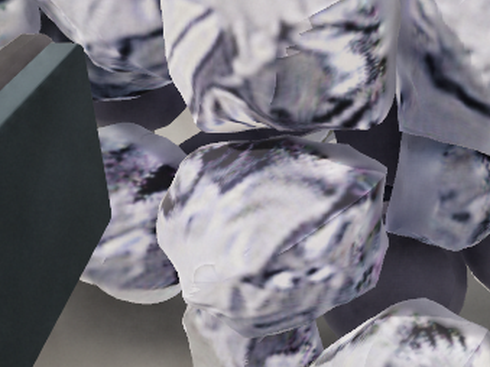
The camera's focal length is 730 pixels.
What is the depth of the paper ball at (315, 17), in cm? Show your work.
Actual size ≈ 3.9 cm
Edges: (163, 21), (400, 16)
Size in the image = √((400 − 163)² + (21 − 16)²) = 237 px
Depth = focal length × actual size ÷ size in the image = 730 × 3.9 ÷ 237 = 12.0 cm
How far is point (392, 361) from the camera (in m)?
0.129
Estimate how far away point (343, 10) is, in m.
0.111
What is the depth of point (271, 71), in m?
0.113
